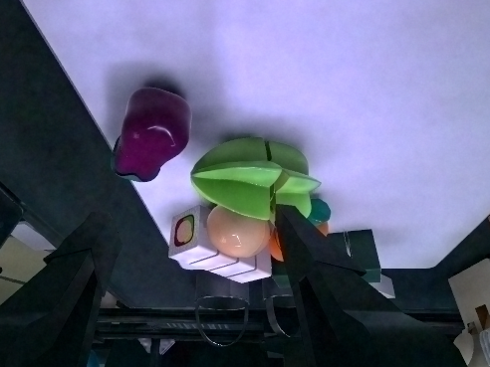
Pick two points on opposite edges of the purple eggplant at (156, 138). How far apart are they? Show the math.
Physical size ~ 3.4 cm
Edges: (121, 127), (186, 147)
Size in pixels = sqrt((186 - 121)**2 + (147 - 127)**2) = 68 px
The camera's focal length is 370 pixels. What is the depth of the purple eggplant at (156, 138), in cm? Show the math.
Distance from the camera = focal length * physical size / size in pixels = 370 * 3.4 / 68 = 18.5 cm
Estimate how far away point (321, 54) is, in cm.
17.7
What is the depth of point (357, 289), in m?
0.107
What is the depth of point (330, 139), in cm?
22.9
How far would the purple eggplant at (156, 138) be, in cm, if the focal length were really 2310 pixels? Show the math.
Distance from the camera = focal length * physical size / size in pixels = 2310 * 3.4 / 68 = 115.5 cm
